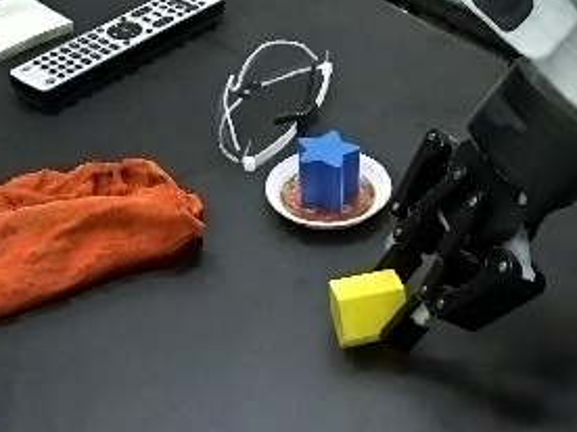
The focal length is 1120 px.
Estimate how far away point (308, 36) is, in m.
0.977
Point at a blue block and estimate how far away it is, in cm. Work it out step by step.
Pixel: (329, 165)
Opposite edges: (329, 132), (329, 210)
Size in pixels = 210 - 132 = 78 px
True size: about 5.4 cm
Distance = focal length * true size / size in pixels = 1120 * 5.4 / 78 = 77.5 cm
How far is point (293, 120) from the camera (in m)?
0.840
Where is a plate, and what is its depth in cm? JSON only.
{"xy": [287, 188], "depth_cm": 78.9}
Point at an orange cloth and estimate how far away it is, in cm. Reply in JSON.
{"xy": [53, 257], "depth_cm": 70.4}
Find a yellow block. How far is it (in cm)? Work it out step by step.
Pixel: (364, 316)
Opposite edges: (362, 275), (375, 339)
Size in pixels = sqrt((375 - 362)^2 + (339 - 275)^2) = 65 px
True size: about 3.9 cm
Distance = focal length * true size / size in pixels = 1120 * 3.9 / 65 = 67.2 cm
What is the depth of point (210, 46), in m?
0.964
